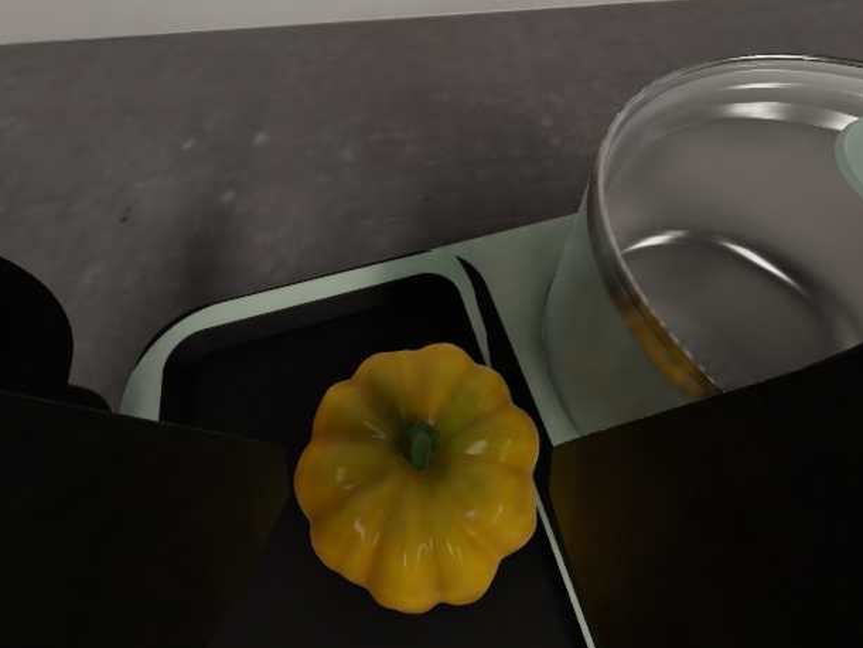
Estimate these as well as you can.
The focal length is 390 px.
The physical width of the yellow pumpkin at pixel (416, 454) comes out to 7.4 centimeters.
